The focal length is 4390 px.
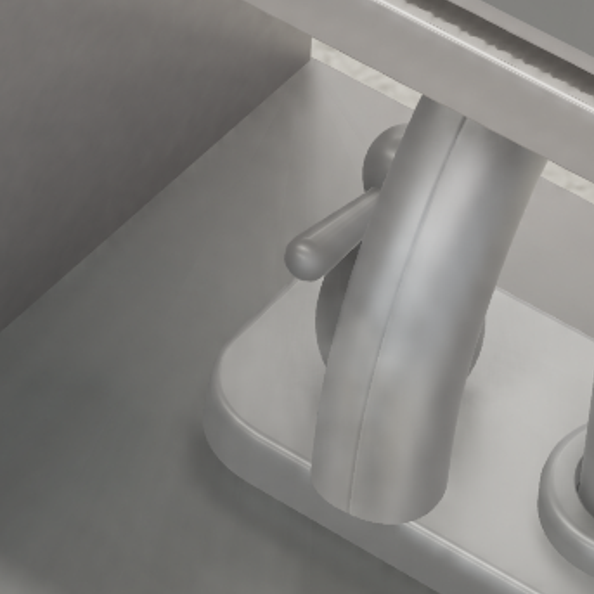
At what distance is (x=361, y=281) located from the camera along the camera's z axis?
1.912ft

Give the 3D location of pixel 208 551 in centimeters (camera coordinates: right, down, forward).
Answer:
(-1.5, 4.3, 74.5)

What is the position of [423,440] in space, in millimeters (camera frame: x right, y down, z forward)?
(17, 19, 588)

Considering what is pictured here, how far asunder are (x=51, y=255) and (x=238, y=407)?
2.03 inches

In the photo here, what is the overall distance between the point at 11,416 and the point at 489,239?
0.203 m

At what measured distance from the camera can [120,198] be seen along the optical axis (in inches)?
31.24

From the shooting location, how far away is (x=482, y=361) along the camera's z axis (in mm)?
763

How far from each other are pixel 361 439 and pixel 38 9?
170 mm

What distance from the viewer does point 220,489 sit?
755 millimetres

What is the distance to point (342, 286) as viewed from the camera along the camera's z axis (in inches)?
29.00

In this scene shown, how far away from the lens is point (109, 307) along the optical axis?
784 mm

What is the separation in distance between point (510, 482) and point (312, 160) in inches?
3.78

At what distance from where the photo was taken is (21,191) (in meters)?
0.761

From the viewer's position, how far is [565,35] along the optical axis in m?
0.503
